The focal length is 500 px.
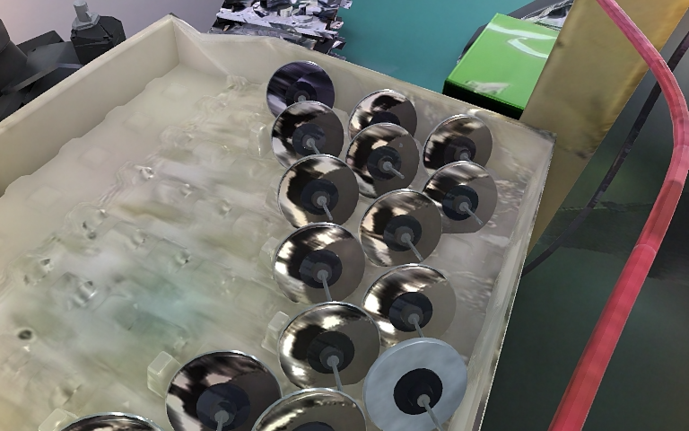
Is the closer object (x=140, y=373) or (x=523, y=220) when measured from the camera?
(x=140, y=373)

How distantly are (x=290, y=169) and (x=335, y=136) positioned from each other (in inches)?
1.85

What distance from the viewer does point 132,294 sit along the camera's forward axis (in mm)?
210

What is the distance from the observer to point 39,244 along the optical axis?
0.222m

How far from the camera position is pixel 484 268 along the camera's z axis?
23.2cm

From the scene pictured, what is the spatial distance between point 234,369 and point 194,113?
173mm

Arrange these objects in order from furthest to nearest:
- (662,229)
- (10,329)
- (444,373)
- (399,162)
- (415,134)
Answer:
(415,134)
(399,162)
(10,329)
(444,373)
(662,229)

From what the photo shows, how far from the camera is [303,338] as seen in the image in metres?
0.181

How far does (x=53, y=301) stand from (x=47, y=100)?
0.104m

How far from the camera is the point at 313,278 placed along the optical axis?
0.679 feet

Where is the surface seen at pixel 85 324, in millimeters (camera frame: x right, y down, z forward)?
(-104, 44, 199)

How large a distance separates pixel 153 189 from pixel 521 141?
188mm

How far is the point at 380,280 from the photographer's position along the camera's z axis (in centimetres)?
19.2

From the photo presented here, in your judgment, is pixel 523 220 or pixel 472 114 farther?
pixel 472 114

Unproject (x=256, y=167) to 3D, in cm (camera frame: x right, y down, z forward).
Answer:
(-4.7, -2.5, 26.1)

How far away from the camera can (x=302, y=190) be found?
22.9 centimetres

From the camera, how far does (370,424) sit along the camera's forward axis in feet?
0.599

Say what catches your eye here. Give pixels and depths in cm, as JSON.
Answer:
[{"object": "flywheel", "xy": [351, 336], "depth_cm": 18.4}, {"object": "red cable", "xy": [590, 368], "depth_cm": 7.9}]
